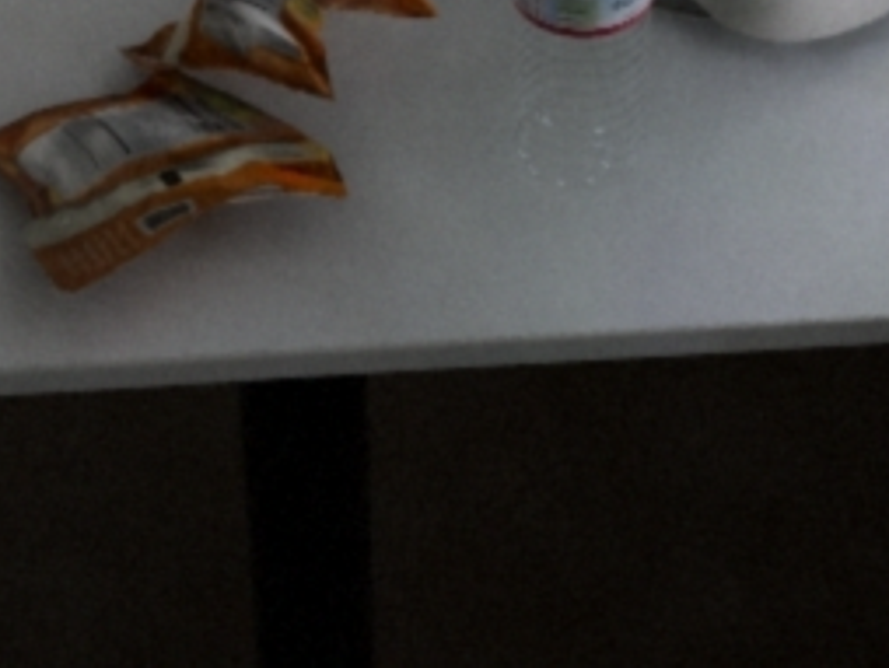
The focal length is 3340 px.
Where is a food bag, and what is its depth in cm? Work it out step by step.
Position in the image: (162, 159)
Edges: (31, 210), (283, 120)
Apparent size = sqrt((283 - 31)^2 + (210 - 120)^2) = 268 px
True size: about 13.0 cm
Depth = focal length * true size / apparent size = 3340 * 13.0 / 268 = 162.0 cm
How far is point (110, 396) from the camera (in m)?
2.492
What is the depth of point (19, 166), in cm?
158.3
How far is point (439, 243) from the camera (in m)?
1.549
